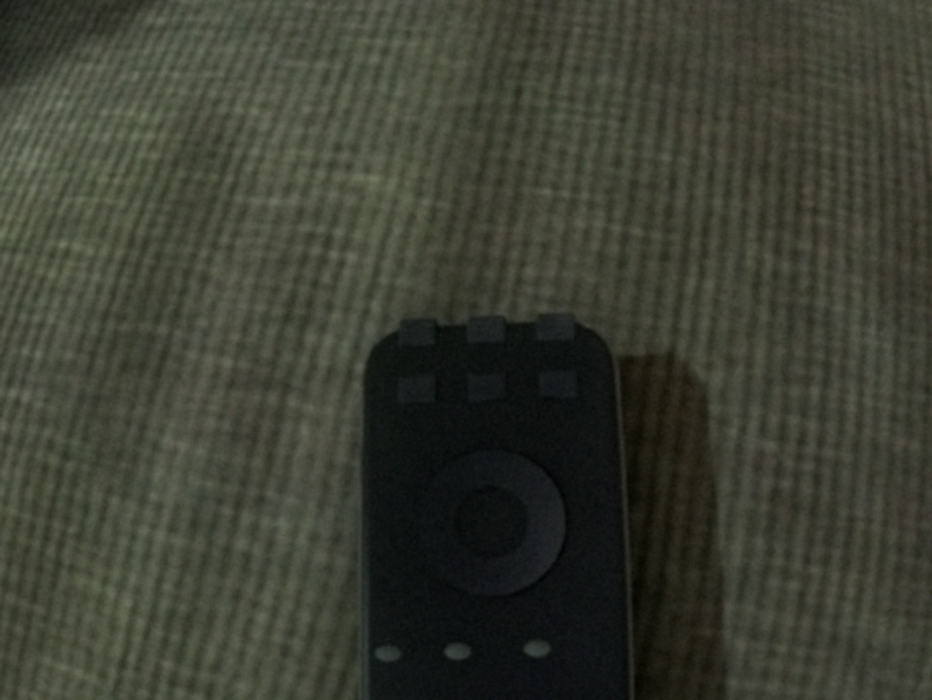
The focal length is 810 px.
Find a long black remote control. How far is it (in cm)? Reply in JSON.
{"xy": [471, 585], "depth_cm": 14.9}
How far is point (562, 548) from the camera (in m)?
0.149
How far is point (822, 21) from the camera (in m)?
0.216
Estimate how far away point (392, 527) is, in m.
0.154
